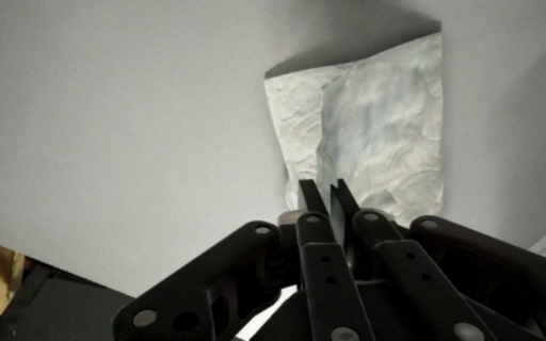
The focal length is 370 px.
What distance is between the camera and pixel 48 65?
0.186m

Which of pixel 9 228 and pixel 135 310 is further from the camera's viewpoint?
pixel 9 228

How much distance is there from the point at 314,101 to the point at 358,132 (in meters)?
0.034

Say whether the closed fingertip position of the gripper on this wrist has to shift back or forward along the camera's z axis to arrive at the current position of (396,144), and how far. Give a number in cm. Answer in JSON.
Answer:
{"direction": "forward", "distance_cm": 2.9}

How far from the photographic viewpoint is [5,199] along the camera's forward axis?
0.733 ft

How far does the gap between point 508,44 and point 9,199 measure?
0.296m

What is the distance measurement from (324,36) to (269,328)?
0.483ft

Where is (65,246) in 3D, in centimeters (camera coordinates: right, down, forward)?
(-13.6, 5.0, 24.3)

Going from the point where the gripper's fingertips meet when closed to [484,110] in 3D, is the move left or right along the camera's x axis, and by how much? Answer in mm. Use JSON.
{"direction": "right", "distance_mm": 99}

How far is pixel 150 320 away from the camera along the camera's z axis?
0.276 ft

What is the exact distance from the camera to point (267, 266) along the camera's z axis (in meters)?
0.119

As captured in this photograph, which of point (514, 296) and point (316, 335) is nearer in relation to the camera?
point (316, 335)

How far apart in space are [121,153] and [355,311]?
0.569ft

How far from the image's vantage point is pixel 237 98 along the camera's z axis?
0.200 metres

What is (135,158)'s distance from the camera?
214 millimetres

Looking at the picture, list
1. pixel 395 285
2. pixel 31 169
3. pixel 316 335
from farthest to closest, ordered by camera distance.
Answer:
pixel 31 169
pixel 395 285
pixel 316 335

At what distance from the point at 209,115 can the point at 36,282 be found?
1.091 feet

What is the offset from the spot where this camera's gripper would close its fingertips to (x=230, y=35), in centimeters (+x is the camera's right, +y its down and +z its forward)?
(-4.3, -8.1, 0.9)

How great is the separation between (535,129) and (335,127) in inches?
5.38

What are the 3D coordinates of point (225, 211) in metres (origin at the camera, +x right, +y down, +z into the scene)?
(-0.030, 0.026, 0.236)

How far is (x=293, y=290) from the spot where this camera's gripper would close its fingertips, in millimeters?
125

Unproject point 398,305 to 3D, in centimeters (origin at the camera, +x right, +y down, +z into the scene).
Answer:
(3.1, 3.3, 9.2)

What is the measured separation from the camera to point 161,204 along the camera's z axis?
231mm

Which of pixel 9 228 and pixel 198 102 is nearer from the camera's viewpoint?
pixel 198 102

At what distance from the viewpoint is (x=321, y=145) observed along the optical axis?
0.542 feet

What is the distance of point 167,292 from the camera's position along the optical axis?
3.67 inches

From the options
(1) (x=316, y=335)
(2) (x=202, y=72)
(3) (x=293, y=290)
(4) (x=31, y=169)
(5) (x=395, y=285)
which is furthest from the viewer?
(3) (x=293, y=290)
